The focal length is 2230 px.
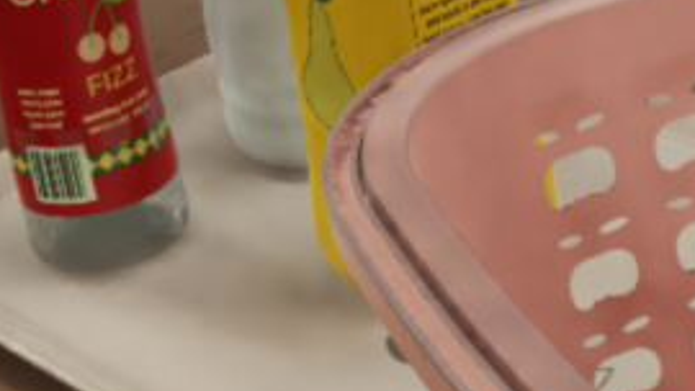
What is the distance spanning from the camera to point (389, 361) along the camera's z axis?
61.1 centimetres

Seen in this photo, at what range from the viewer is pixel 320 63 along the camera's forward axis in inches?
24.01

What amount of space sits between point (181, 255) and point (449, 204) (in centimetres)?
31.8

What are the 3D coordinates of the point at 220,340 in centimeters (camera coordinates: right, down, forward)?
(-3.6, 4.1, 63.6)

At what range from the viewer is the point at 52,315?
66.5cm

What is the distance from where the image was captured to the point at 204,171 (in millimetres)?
734

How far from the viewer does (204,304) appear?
655mm

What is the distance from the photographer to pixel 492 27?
15.28 inches

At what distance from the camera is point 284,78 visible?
703 mm

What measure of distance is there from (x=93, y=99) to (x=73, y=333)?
2.71 inches

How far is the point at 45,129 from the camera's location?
25.97 inches

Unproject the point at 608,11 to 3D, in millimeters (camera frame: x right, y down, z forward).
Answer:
(46, -32, 391)

